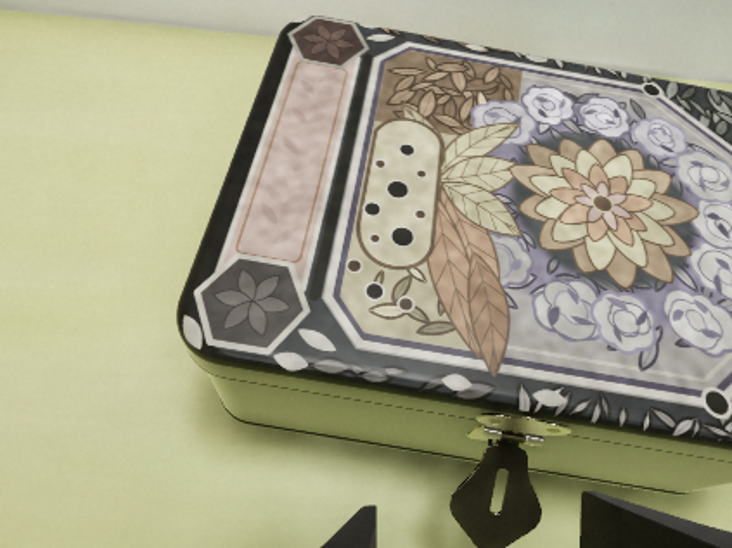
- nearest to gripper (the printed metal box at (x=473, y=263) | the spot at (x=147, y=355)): printed metal box
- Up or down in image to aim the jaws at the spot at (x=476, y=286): up
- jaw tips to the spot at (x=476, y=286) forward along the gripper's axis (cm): 3
